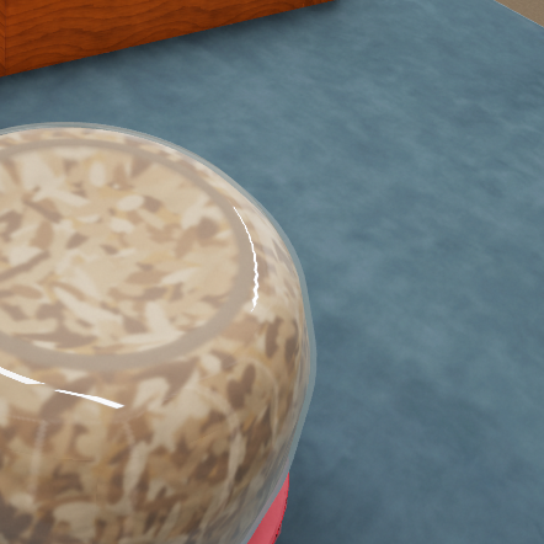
<question>Could you tell me how far apart pixel (506, 312) and pixel (484, 21) really are?
A: 235mm B: 146mm</question>
<answer>A</answer>
<question>Which is nearer to us in this shot, pixel (298, 521) or pixel (528, 206)?
A: pixel (298, 521) B: pixel (528, 206)</question>
<answer>A</answer>
<question>Figure out whether pixel (506, 312) or pixel (291, 62) is nearer the camera.
A: pixel (506, 312) B: pixel (291, 62)</question>
<answer>A</answer>
<question>need distance pixel (378, 393) to pixel (528, 206)
A: 74mm B: 39mm C: 142mm D: 273mm</question>
<answer>C</answer>
<question>For this image, determine the depth of pixel (378, 393).
A: 475mm B: 303mm</question>
<answer>B</answer>
<question>Which object lies further away from the lens, pixel (484, 21) or pixel (415, 101)?
A: pixel (484, 21) B: pixel (415, 101)</question>
<answer>A</answer>
<question>Give the 3D distance separating pixel (298, 521) and pixel (415, 101).
A: 421mm B: 245mm C: 142mm</question>
<answer>B</answer>
